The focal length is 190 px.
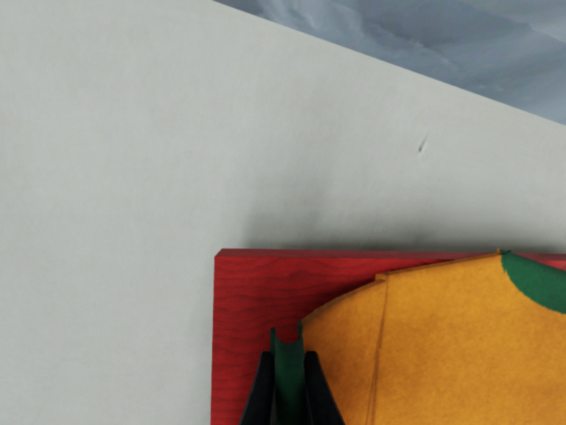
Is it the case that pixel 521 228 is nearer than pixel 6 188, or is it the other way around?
pixel 6 188

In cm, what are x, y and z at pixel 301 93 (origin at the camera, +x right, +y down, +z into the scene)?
(1.8, -11.6, 18.9)

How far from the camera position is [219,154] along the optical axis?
185mm

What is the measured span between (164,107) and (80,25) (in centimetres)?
9.3

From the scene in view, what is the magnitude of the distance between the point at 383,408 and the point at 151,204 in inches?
9.12

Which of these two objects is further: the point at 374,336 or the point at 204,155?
the point at 204,155

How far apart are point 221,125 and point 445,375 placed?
252 millimetres

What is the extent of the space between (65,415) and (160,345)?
10.5 cm

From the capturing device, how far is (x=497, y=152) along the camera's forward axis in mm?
213

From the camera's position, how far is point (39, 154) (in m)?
0.17

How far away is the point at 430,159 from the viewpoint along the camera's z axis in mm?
206

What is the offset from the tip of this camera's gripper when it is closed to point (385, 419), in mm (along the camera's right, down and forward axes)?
(60, 56, 30)

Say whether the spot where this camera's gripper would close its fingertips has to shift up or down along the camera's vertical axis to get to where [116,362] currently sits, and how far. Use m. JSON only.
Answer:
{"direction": "down", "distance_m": 0.071}

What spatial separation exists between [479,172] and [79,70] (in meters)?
0.40

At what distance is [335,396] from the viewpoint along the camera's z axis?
10.4cm

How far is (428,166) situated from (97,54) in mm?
330

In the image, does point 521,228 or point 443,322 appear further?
point 521,228

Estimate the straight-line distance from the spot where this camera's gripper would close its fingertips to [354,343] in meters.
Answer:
0.04

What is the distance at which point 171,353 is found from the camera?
0.19 meters

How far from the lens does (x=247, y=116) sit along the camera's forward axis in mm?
185

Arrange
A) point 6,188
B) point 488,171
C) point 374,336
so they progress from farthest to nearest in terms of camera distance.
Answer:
1. point 488,171
2. point 6,188
3. point 374,336

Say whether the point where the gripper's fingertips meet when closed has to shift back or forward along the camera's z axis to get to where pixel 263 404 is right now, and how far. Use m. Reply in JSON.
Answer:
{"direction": "back", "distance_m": 0.023}

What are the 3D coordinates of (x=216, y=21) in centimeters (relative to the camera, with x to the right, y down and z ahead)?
(-6.1, -17.5, 17.8)

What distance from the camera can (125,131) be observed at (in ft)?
0.58

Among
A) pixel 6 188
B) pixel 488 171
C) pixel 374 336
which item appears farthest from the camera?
pixel 488 171

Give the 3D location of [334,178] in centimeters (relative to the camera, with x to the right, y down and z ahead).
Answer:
(5.2, -3.4, 19.7)

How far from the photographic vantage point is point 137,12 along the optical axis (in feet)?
0.56
